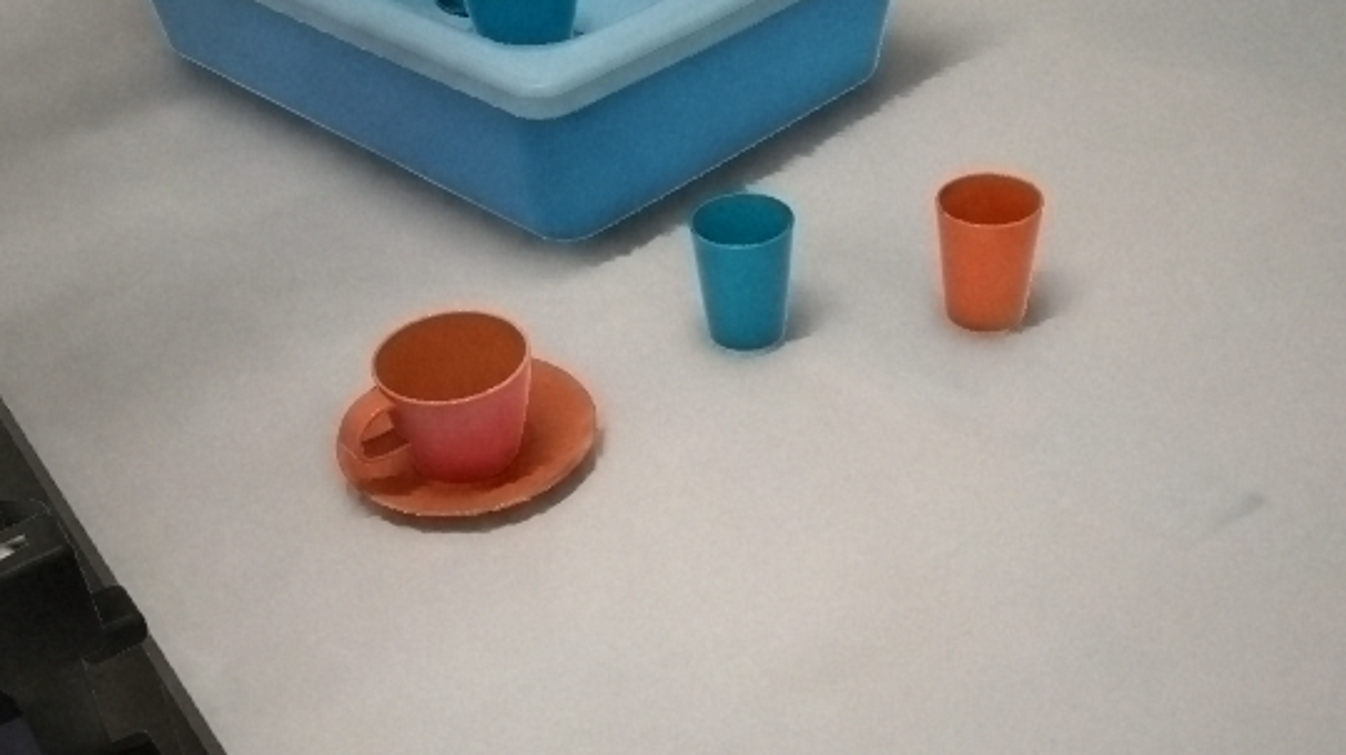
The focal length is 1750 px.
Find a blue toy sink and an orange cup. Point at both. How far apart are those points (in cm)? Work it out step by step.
Blue toy sink: pixel (664, 6), depth ≈ 74.5 cm
Orange cup: pixel (457, 432), depth ≈ 62.1 cm
Gap across the image ≈ 19.2 cm
Depth gap = 74.5 − 62.1 = 12.4 cm
Straight-line distance = √(gap across the image² + depth gap²) = √(19.2² + 12.4²) = 22.9 cm
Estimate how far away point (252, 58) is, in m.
0.901
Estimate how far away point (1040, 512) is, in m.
0.606
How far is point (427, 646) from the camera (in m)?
0.582
